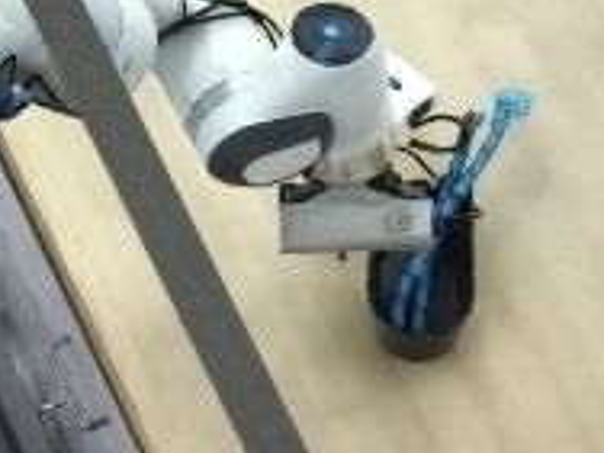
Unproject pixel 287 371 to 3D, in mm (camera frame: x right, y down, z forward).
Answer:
(-13, 130, 4277)

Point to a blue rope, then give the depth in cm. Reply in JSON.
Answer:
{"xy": [477, 165], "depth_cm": 431.2}

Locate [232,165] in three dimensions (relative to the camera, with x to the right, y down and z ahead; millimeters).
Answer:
(-58, -51, 4009)

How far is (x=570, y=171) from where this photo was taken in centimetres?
439.9

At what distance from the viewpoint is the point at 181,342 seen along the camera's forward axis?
4.289 meters

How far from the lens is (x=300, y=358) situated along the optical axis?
14.056 feet

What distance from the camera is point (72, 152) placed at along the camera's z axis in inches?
172.85

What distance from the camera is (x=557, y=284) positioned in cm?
433.5

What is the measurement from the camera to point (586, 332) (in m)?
4.309

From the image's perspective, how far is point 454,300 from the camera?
4.317 meters

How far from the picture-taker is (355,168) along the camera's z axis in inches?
161.45

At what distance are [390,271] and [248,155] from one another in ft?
1.206
